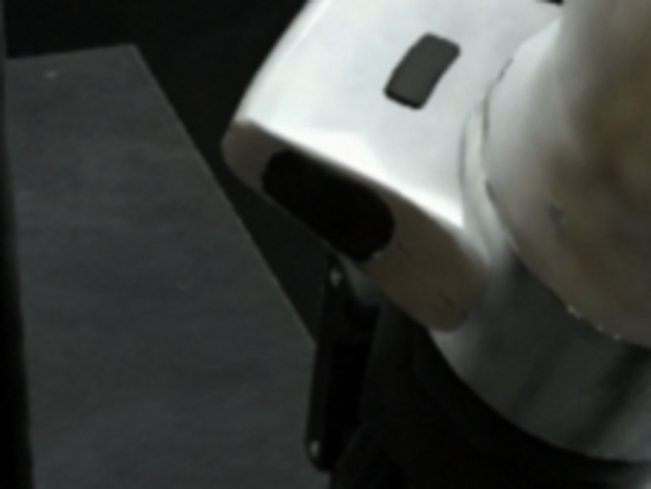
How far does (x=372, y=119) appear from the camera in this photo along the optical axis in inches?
36.12

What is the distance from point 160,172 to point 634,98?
0.66 m

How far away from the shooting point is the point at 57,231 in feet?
4.76

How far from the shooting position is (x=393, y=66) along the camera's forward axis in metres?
0.93

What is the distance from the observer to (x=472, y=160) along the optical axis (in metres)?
0.91

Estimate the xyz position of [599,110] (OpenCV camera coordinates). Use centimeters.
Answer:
(5.4, -2.6, 85.2)

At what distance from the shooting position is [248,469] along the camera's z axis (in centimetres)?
129.5

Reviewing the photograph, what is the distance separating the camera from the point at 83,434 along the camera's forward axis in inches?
51.92

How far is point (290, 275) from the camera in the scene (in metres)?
1.66

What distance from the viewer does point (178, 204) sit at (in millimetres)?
1469

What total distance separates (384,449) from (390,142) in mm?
93

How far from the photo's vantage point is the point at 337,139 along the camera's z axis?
914 millimetres

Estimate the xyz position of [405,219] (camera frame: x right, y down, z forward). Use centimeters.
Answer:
(1.7, -0.5, 90.9)

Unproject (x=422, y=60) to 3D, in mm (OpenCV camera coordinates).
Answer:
(21, -39, 927)
